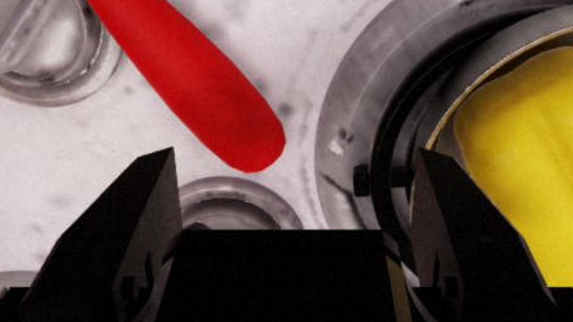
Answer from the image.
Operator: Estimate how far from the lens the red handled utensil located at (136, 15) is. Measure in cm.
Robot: 18.0
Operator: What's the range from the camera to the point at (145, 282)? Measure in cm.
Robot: 12.5
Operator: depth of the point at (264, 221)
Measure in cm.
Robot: 21.4
